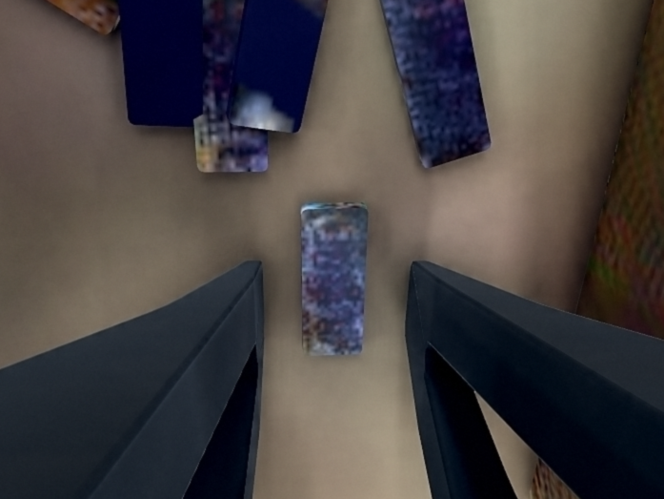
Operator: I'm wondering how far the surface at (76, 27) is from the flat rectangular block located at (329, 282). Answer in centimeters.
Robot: The vector from the flat rectangular block located at (329, 282) to the surface at (76, 27) has a length of 5.2 cm.
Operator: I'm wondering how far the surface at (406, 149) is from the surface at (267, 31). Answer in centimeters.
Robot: The vector from the surface at (267, 31) to the surface at (406, 149) has a length of 2.7 cm.
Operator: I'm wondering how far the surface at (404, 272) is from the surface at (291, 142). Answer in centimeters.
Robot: The vector from the surface at (291, 142) to the surface at (404, 272) has a length of 2.9 cm.
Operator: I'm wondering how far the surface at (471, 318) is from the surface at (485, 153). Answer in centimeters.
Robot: The vector from the surface at (485, 153) to the surface at (471, 318) has a length of 3.4 cm.
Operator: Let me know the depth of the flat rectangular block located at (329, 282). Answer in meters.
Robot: The distance from the camera to the flat rectangular block located at (329, 282) is 0.093 m.
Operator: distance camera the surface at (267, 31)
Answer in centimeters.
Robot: The surface at (267, 31) lies at roughly 7.2 cm from the camera.
